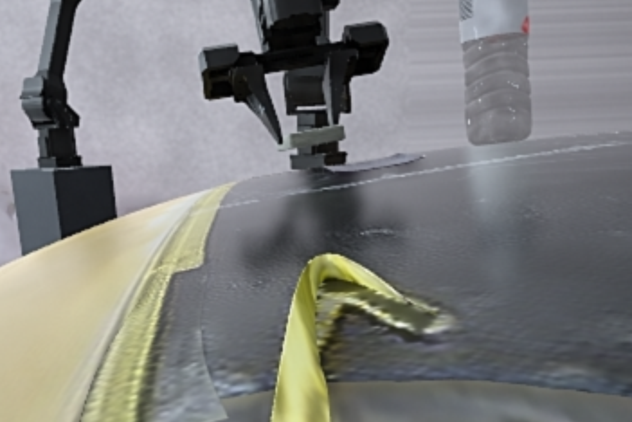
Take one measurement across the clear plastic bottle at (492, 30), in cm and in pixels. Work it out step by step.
Physical size ≈ 6.3 cm
Opposite edges: (461, 32), (528, 28)
Size in the image = √((528 - 461)² + (32 - 28)²) = 67 px
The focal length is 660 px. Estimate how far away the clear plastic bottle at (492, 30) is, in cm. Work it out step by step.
Depth = focal length · physical size / size in the image = 660 · 6.3 / 67 = 62.1 cm
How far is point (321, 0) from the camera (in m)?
0.606
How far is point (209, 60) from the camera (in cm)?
62.9
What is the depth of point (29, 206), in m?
1.312
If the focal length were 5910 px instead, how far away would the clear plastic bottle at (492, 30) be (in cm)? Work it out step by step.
Depth = focal length · physical size / size in the image = 5910 · 6.3 / 67 = 555.7 cm
